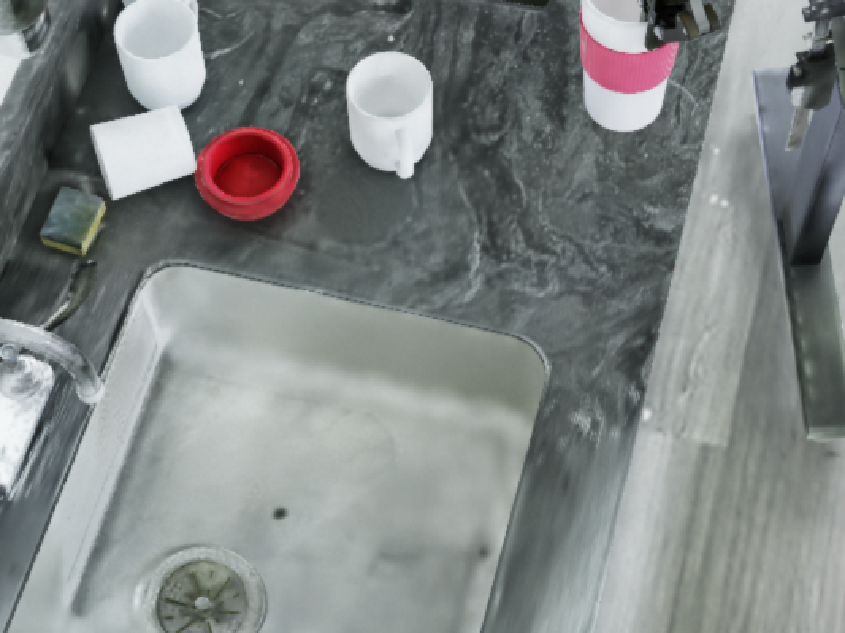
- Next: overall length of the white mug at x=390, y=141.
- About 0.11 m
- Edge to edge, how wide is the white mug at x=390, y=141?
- About 0.08 m
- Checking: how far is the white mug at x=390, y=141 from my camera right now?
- About 1.63 m
